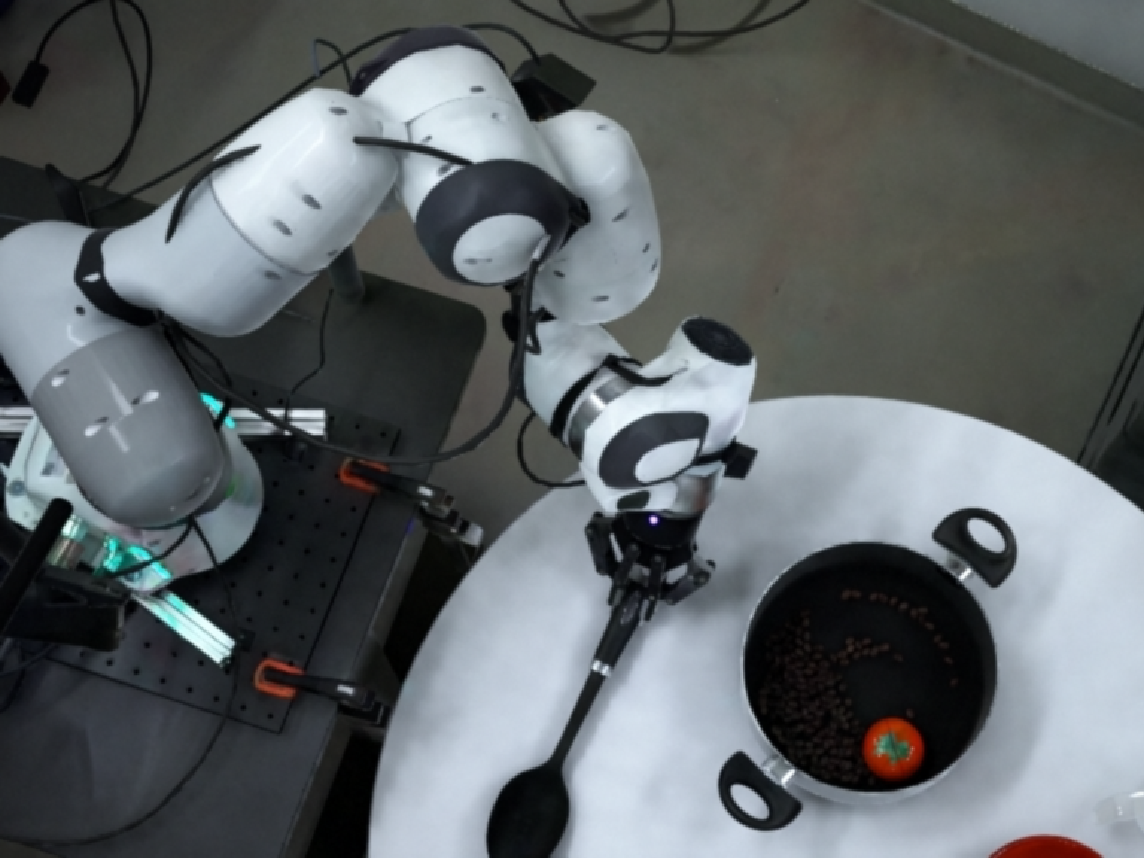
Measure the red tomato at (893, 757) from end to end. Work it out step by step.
Real size ≈ 5.9 cm
Edges: (893, 717), (893, 780)
Apparent size = 780 − 717 = 63 px
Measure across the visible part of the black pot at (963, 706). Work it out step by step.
Real size ≈ 25.0 cm
Edges: (742, 646), (996, 692)
Apparent size = √((996 − 742)² + (692 − 646)²) = 258 px
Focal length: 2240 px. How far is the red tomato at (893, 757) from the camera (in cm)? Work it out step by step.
Depth = focal length × real size ÷ apparent size = 2240 × 5.9 ÷ 63 = 209.8 cm
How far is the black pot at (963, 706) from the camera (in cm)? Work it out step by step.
Depth = focal length × real size ÷ apparent size = 2240 × 25.0 ÷ 258 = 217.1 cm
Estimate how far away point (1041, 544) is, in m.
2.265
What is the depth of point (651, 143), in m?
3.190
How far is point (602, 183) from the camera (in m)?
1.670
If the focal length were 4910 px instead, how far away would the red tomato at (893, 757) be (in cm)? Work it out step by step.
Depth = focal length × real size ÷ apparent size = 4910 × 5.9 ÷ 63 = 459.8 cm
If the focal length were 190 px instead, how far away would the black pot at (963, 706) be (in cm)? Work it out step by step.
Depth = focal length × real size ÷ apparent size = 190 × 25.0 ÷ 258 = 18.4 cm
